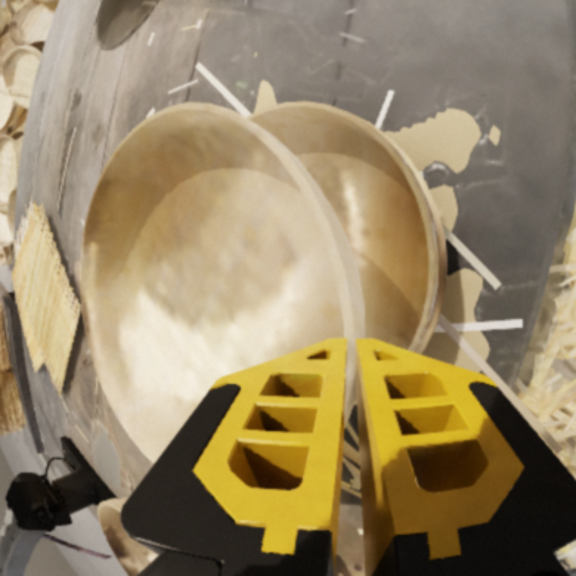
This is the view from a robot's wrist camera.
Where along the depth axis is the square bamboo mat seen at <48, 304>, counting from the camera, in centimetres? about 45.1 cm
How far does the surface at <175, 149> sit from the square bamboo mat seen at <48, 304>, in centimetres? about 43.4 cm
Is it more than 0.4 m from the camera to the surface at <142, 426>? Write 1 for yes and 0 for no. 0
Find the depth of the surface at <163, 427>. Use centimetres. about 17.7 cm
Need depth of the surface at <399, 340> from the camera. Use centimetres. about 16.8 cm
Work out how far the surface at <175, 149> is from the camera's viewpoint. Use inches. about 6.0 in
